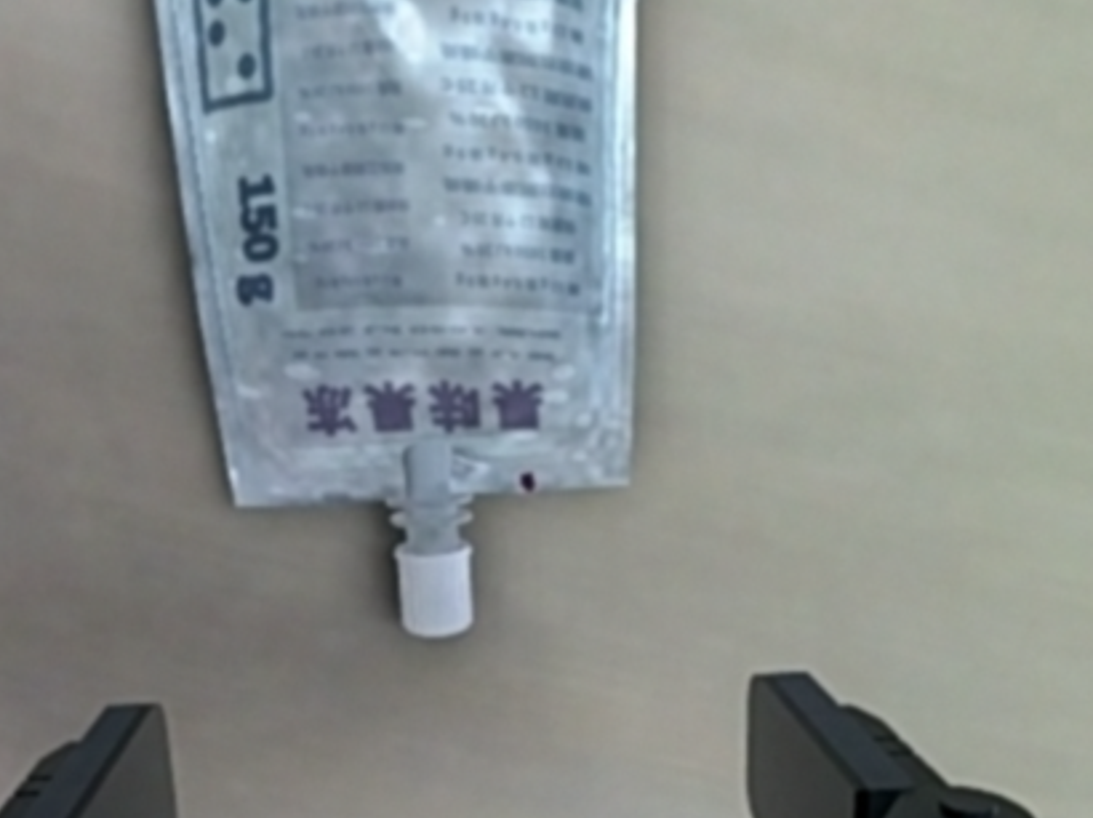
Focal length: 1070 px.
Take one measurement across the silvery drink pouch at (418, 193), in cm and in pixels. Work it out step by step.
Real span ~ 8.3 cm
Opposite edges: (181, 193), (633, 193)
Apparent span = 633 - 181 = 452 px
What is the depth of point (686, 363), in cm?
21.1
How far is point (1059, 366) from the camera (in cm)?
21.0
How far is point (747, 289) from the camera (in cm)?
20.7
